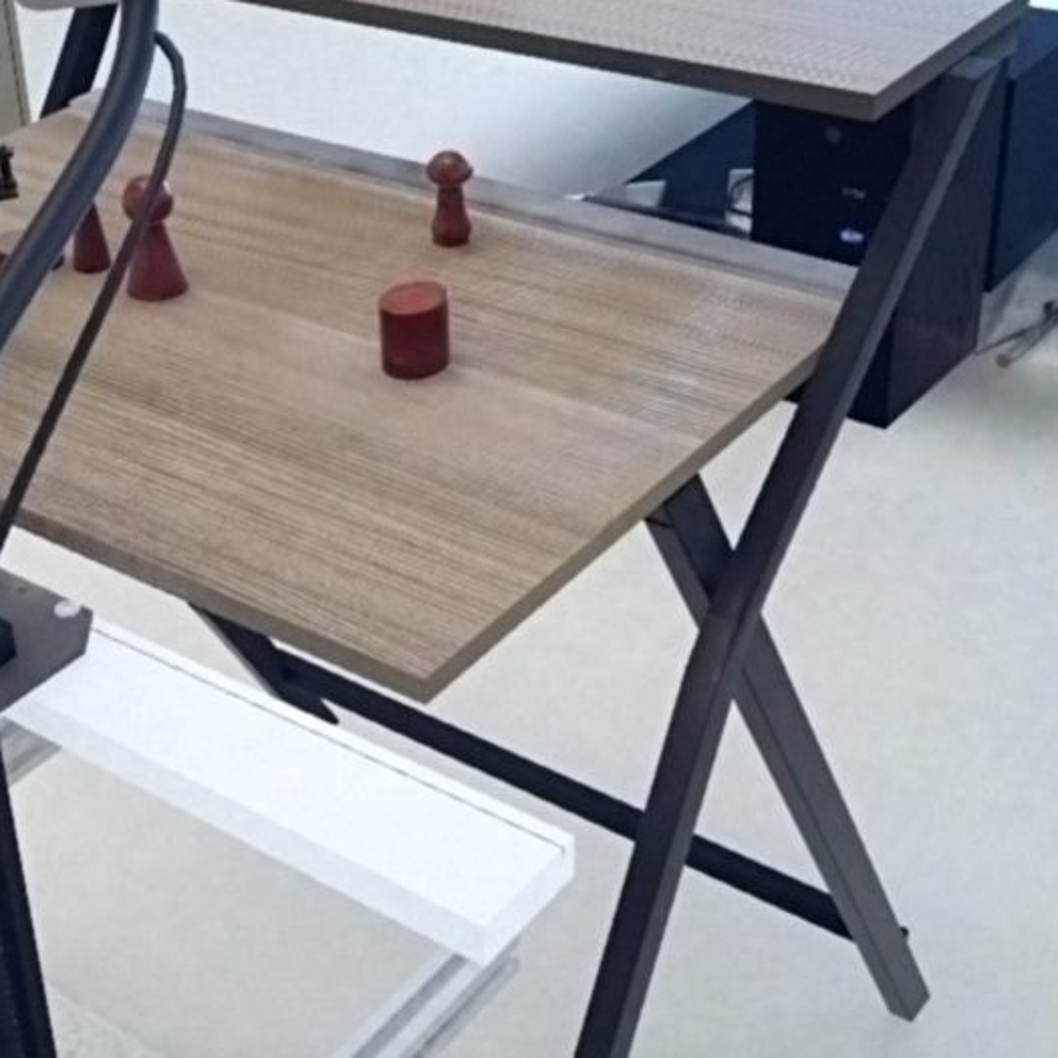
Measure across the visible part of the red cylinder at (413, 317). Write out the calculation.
Physical span: about 5.3 cm
Opposite edges: (412, 282), (417, 378)
Span in pixels = sqrt((417 - 412)^2 + (378 - 282)^2) = 96 px
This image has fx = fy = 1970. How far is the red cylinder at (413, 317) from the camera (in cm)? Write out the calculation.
Distance = focal length * physical span / span in pixels = 1970 * 5.3 / 96 = 108.8 cm
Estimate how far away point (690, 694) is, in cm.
102.6
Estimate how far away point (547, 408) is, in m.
1.02
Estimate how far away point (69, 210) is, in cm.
55.2
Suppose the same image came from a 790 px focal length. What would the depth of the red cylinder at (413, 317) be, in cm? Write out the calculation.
Distance = focal length * physical span / span in pixels = 790 * 5.3 / 96 = 43.6 cm
